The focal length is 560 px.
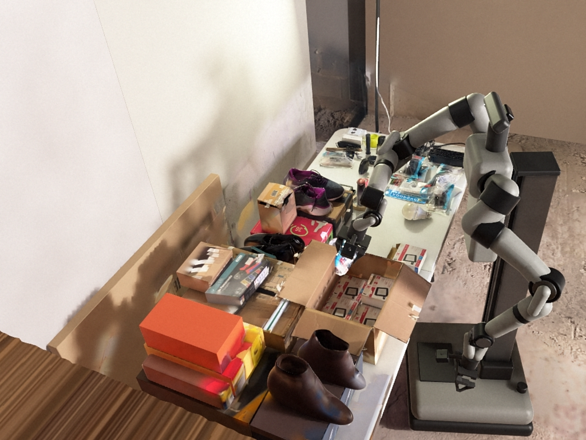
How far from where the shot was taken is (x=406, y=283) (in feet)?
5.944

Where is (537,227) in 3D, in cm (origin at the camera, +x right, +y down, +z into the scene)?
(79.0, 2.5, 180.3)

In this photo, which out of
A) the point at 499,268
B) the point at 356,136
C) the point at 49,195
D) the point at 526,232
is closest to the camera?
the point at 49,195

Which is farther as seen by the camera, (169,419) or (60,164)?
(60,164)

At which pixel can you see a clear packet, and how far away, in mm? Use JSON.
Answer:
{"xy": [325, 159], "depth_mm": 2682}

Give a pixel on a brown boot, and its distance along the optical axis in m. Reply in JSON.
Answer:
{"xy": [298, 380], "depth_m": 1.481}

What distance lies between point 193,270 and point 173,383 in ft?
1.257

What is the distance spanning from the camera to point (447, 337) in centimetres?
248.2

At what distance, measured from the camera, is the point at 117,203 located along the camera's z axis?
1.831 meters

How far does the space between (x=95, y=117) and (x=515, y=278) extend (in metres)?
1.491

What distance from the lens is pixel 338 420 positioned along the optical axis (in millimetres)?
1505

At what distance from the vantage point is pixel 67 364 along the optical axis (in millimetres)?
1313

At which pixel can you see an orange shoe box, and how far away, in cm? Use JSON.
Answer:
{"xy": [200, 337], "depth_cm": 157.4}

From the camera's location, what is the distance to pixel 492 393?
225.2 cm

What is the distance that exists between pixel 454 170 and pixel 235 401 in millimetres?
1480

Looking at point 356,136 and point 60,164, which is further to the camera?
point 356,136

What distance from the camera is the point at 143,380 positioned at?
66.98 inches

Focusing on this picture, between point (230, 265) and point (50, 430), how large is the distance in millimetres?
815

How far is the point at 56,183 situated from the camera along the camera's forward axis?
1.583 meters

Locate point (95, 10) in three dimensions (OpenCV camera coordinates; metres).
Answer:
(-0.557, -0.592, 1.577)
